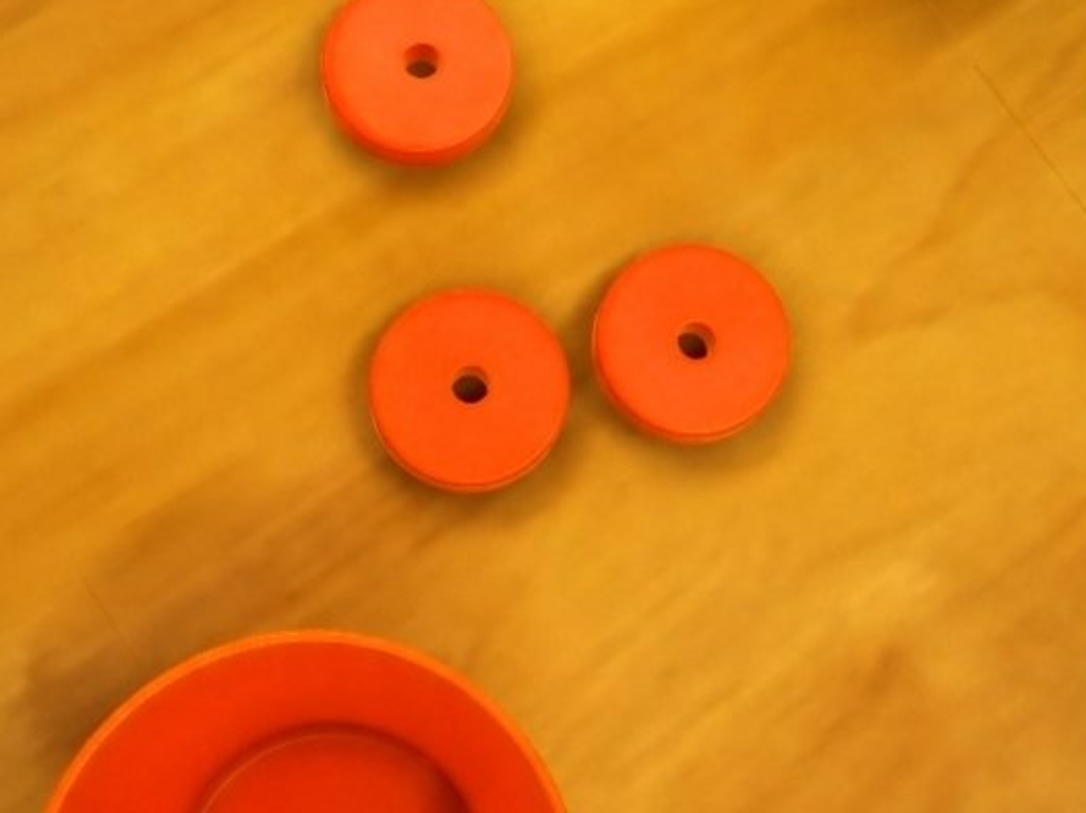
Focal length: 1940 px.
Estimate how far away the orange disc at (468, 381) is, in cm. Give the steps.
Real size: about 3.8 cm
Edge pixels: (468, 290), (468, 492)
Size in the image = 492 - 290 = 202 px
Distance from the camera = focal length * real size / size in the image = 1940 * 3.8 / 202 = 36.5 cm
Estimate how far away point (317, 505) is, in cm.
36.2
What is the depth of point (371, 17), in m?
0.378
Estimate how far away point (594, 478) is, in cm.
36.8
